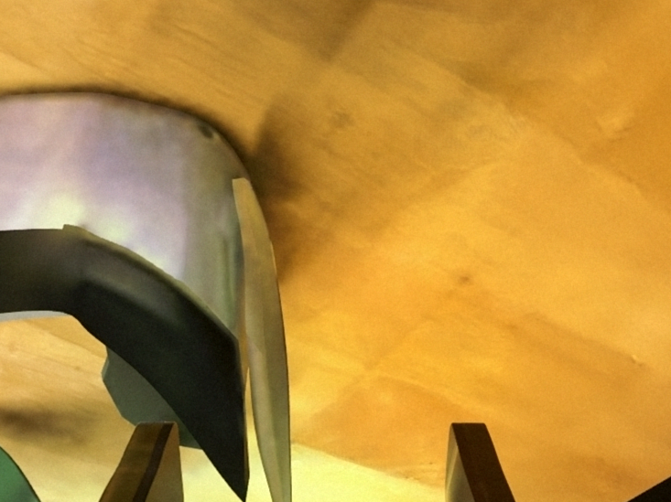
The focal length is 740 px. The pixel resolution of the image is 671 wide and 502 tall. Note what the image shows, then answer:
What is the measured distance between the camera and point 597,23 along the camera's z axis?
257 millimetres

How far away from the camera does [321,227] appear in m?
0.314

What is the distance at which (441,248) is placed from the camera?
0.326 metres

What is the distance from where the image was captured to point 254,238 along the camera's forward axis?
0.810 ft

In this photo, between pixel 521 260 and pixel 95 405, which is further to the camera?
pixel 95 405

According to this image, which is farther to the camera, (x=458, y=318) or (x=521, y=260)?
(x=458, y=318)

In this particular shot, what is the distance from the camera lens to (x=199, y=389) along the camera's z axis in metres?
0.233

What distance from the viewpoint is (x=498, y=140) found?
0.947ft

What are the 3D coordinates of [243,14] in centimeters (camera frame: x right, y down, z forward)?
(-3.1, -8.0, 24.8)

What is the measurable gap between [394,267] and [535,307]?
75 millimetres

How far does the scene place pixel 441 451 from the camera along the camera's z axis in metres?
0.437

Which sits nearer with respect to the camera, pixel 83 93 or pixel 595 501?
pixel 83 93

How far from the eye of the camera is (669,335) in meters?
0.375

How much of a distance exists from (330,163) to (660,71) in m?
0.127

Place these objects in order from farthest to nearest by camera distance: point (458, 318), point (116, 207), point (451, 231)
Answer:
point (458, 318) > point (451, 231) > point (116, 207)

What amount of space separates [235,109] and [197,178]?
34mm

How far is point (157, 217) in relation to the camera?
24.3 cm

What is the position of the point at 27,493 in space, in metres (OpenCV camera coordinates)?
(-0.141, 0.111, 0.341)

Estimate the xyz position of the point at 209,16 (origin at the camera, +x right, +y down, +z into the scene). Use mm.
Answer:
(-43, -79, 248)

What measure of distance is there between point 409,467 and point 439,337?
0.119m

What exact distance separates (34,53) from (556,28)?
0.181 metres

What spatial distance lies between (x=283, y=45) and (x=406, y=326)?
15.9 cm

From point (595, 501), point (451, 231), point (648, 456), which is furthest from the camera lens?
point (595, 501)
